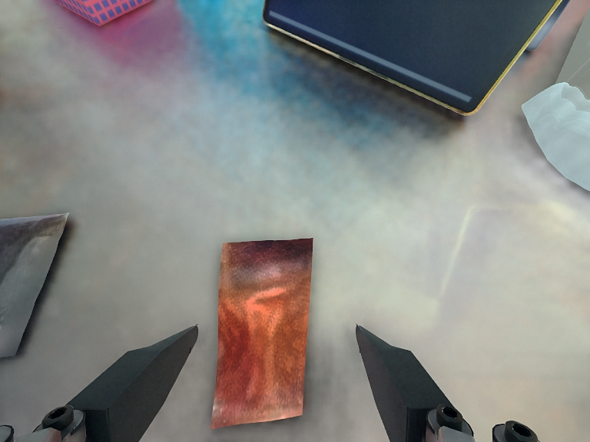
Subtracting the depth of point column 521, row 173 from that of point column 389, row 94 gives 0.041 meters.
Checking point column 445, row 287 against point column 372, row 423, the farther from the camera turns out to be point column 445, row 287.
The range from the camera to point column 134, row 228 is 0.177 meters.
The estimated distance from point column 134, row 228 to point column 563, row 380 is 0.282 meters.
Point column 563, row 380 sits 0.138 meters from the camera.
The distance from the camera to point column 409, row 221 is 0.181 meters.
